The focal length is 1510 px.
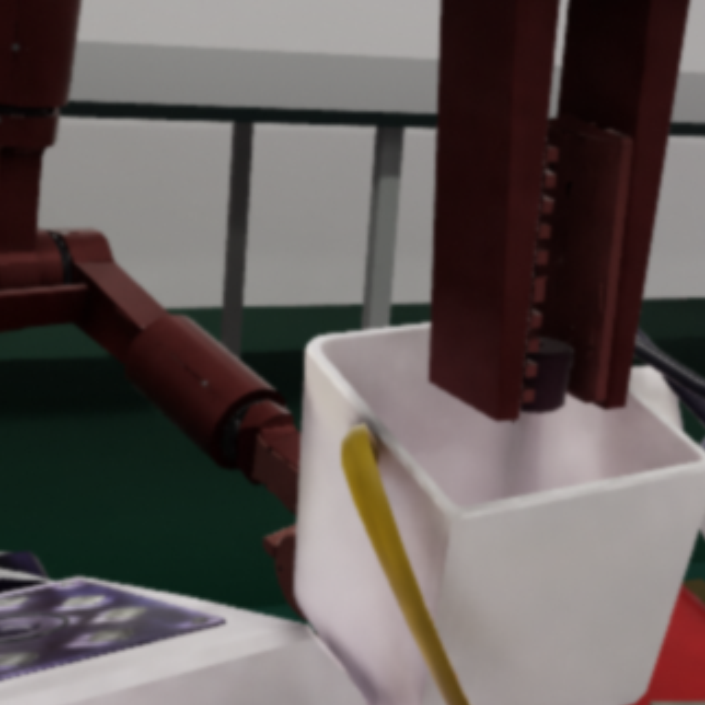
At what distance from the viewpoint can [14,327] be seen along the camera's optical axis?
3.452ft

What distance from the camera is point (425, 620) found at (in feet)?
0.697

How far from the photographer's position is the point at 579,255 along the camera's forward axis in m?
0.241

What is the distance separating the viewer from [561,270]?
0.808 feet

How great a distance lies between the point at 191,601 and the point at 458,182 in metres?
0.078

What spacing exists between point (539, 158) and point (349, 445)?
0.167 ft

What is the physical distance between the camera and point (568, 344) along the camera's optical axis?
0.245 meters

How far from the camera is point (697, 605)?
4.559ft

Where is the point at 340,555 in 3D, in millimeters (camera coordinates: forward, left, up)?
(256, 2, -34)

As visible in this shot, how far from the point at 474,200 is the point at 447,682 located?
0.071 meters

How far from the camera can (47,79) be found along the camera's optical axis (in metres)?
1.009

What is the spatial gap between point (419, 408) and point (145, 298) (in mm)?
815

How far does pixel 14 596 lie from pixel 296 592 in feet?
0.161

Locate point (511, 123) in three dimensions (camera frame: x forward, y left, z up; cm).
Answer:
(21.9, -2.3, 3.4)

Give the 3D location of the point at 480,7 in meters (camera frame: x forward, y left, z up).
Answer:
(0.222, -0.019, 0.052)

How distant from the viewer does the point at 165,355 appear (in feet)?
3.296

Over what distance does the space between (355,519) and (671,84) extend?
8.6 cm

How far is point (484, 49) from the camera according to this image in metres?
0.223
